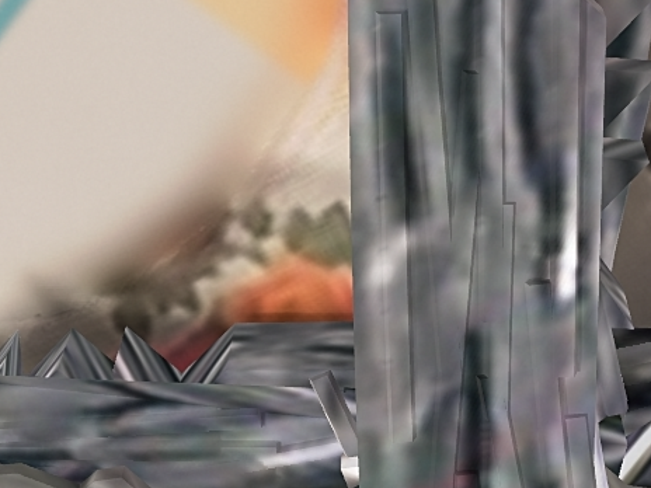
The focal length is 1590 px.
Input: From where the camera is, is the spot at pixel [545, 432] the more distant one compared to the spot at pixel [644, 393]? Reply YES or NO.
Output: NO
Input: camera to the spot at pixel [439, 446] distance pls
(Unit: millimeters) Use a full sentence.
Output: Seen from the camera, the spot at pixel [439, 446] lies at a depth of 163 mm.
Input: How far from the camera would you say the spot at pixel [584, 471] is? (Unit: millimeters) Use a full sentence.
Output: In this image, the depth of the spot at pixel [584, 471] is roughly 162 mm.
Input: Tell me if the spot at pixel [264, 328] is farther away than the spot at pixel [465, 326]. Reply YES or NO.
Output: YES
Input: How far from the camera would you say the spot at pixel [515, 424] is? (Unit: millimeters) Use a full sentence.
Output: The distance from the camera to the spot at pixel [515, 424] is 162 mm.
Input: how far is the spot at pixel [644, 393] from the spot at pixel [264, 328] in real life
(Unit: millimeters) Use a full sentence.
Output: Measured in 3D, the distance from the spot at pixel [264, 328] to the spot at pixel [644, 393] is 51 mm.
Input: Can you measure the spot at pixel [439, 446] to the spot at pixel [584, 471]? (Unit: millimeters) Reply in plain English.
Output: Straight-line distance, the spot at pixel [439, 446] to the spot at pixel [584, 471]: 15 mm.
